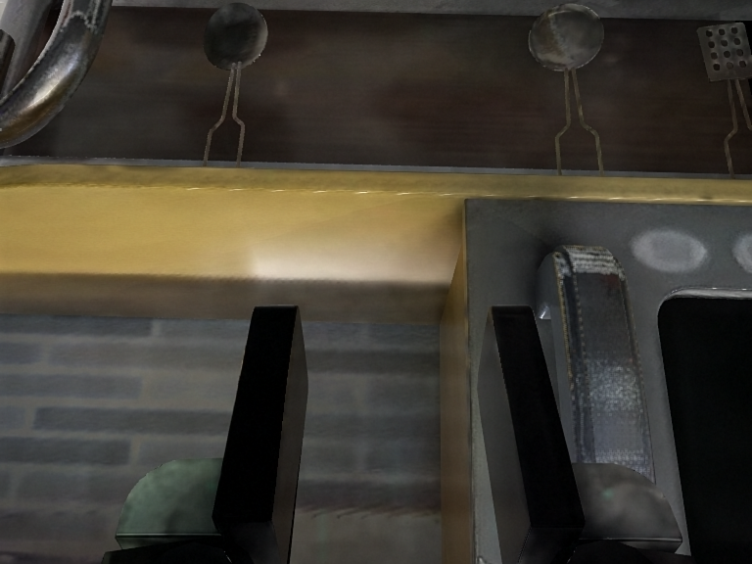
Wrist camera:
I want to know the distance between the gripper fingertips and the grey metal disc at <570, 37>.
around 33.9 centimetres
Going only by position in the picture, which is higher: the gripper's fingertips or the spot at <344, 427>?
the gripper's fingertips
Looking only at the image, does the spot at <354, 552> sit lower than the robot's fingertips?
yes
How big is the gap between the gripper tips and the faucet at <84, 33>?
around 24.4 centimetres
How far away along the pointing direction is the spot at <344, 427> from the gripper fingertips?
around 11.2 centimetres
